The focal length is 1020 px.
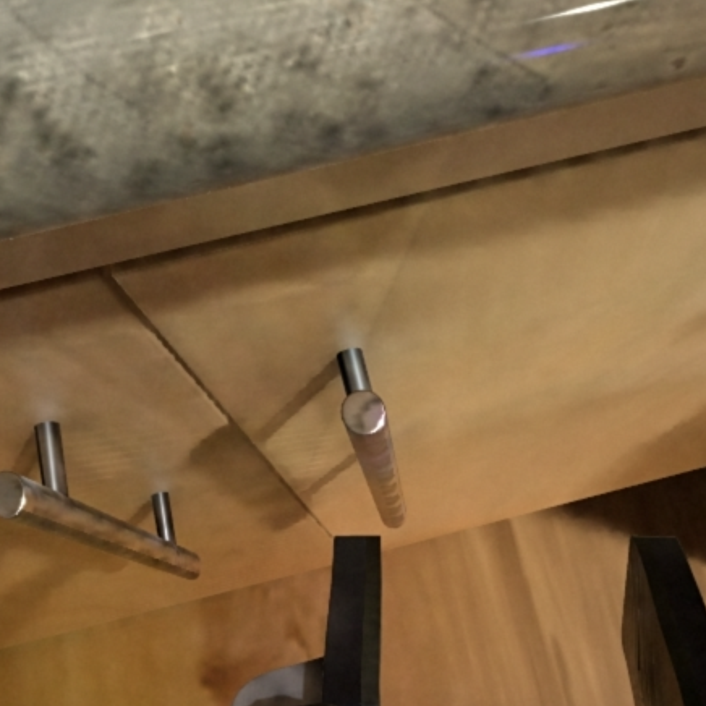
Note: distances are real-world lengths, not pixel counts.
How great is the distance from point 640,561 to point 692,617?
0.046 ft

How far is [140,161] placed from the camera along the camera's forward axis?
0.341 feet

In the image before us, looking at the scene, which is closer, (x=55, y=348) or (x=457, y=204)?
(x=457, y=204)

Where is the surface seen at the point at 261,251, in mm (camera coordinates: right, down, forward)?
(-19, -22, 218)

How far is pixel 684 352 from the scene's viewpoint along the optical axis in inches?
15.88

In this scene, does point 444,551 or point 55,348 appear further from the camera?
point 444,551

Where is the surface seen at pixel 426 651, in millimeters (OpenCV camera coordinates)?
(66, 262, 904)

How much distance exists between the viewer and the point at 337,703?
0.125 metres

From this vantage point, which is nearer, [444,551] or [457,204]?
[457,204]

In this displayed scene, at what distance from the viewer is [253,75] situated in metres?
0.100

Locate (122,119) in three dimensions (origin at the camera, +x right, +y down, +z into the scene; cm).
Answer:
(-2.3, -2.3, 10.1)

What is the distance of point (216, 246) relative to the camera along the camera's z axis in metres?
0.214

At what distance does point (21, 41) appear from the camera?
9.9 cm

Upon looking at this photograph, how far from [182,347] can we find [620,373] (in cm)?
21.4

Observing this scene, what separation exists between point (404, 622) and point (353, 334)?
26.54 inches

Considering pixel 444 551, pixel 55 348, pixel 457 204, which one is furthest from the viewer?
pixel 444 551

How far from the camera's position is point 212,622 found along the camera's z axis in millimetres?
925

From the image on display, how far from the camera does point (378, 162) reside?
0.637 ft

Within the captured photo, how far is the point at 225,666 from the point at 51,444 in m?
0.666

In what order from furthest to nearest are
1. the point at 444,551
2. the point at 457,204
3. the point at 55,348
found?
the point at 444,551, the point at 55,348, the point at 457,204

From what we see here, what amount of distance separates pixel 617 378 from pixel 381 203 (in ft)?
0.771

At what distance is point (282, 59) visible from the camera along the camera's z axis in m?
0.099

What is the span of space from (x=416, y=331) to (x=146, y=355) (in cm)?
7.8
